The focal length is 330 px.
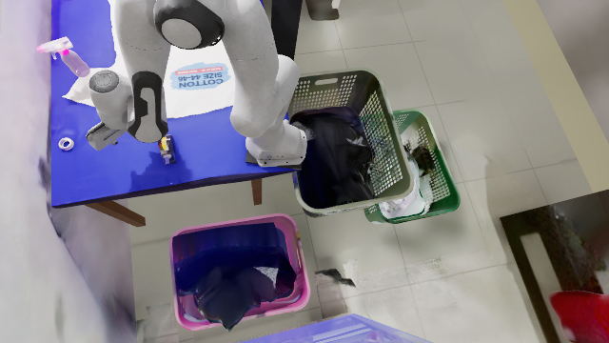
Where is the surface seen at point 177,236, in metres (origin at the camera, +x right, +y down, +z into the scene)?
(-0.566, 0.290, 1.484)

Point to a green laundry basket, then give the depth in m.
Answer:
(453,204), 1.757 m

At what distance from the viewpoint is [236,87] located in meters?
0.818

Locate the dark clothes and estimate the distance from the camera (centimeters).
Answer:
[217,266], 137.5 centimeters

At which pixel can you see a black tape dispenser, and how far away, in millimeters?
(169, 149), 1154 millimeters

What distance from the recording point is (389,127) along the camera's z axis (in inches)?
55.04

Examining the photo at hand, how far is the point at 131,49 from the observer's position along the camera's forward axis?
27.09 inches

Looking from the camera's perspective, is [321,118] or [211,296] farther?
[321,118]

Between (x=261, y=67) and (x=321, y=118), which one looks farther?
(x=321, y=118)

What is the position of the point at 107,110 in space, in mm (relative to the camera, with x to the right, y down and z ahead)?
(-516, -161, 871)

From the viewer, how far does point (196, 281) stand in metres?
1.398

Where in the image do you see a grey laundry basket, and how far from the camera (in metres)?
[398, 191], 1.346 metres

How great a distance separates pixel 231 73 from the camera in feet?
4.273

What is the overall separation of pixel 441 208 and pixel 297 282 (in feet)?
2.907

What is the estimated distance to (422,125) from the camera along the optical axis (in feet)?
6.284

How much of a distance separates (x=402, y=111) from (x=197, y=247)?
127.4 centimetres

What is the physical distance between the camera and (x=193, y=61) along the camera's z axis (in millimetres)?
1298

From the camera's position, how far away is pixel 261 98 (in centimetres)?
80.9

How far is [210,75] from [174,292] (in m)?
0.913

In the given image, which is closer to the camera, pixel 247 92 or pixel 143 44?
pixel 143 44

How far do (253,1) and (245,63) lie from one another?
12.6 centimetres
